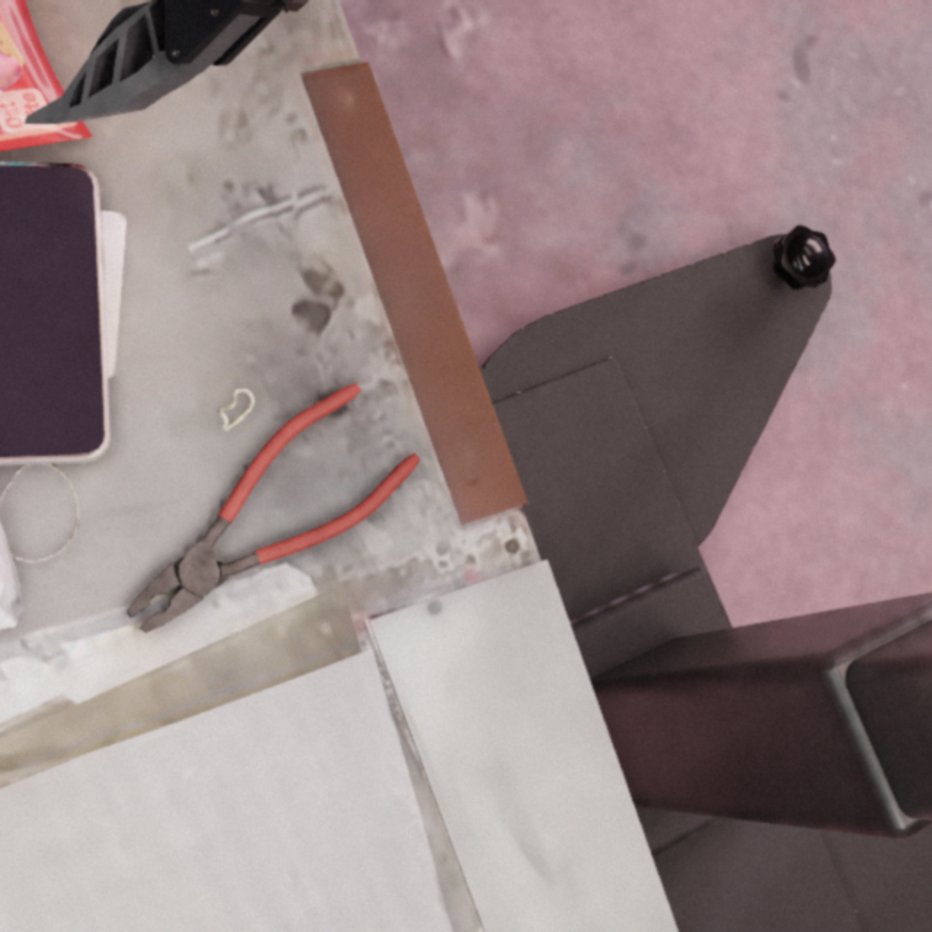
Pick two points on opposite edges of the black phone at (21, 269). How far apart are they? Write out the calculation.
True size: about 15.0 cm
Endpoints: (16, 161), (30, 464)
Size in the image = sqrt((30 - 16)^2 + (464 - 161)^2) = 303 px
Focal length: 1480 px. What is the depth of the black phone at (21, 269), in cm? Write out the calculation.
Depth = focal length * true size / size in the image = 1480 * 15.0 / 303 = 73.3 cm
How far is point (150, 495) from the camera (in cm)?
73.4
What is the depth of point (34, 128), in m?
0.733
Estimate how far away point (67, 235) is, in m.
0.729
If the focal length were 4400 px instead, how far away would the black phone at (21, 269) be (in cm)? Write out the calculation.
Depth = focal length * true size / size in the image = 4400 * 15.0 / 303 = 217.8 cm
